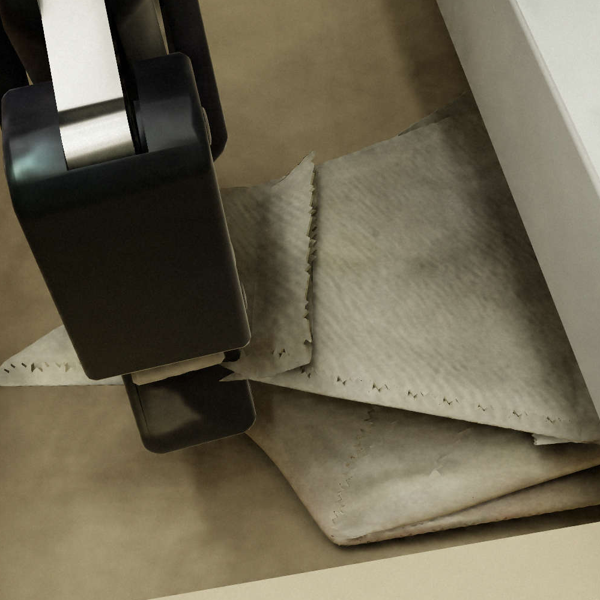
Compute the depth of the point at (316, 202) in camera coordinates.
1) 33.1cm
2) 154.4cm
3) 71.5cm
1) 33.1cm
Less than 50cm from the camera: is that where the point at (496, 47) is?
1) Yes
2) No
1) Yes
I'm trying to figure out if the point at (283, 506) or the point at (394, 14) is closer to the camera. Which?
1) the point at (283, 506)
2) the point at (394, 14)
1) the point at (283, 506)
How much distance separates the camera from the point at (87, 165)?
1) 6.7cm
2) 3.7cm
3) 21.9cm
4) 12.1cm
3) 21.9cm
